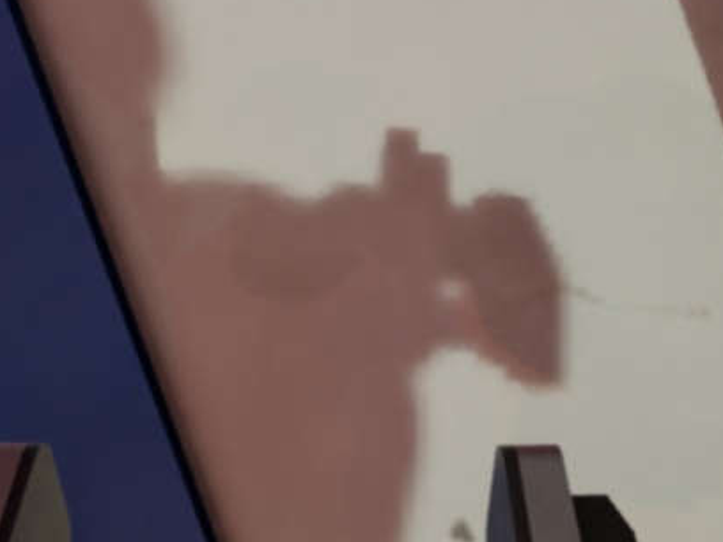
Input: how much to nudge the hand left or right for the spot at pixel 349,52
In m, please.
Output: right 0.01
Input: What lateral correction lines the TCP up with the spot at pixel 674,96, in m?
Output: right 0.08
Input: How far ahead of the fingertips is the spot at pixel 349,52, measured along the gripper's pointing direction, in m?
Output: 0.14
